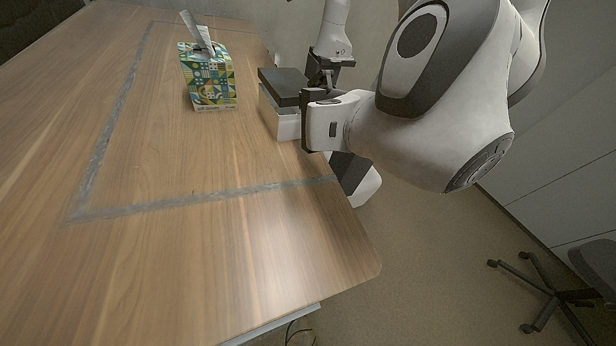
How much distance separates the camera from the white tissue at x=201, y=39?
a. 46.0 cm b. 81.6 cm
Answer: a
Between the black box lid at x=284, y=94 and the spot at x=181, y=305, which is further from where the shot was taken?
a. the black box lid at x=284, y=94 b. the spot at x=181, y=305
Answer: a
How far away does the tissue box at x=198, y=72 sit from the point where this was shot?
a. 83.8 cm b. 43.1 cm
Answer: b
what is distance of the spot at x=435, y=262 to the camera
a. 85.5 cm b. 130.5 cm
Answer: b
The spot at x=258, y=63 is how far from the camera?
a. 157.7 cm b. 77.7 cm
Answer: b
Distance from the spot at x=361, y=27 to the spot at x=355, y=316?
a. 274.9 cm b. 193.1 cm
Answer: b
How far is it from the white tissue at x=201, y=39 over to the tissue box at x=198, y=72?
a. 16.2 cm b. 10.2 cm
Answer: b
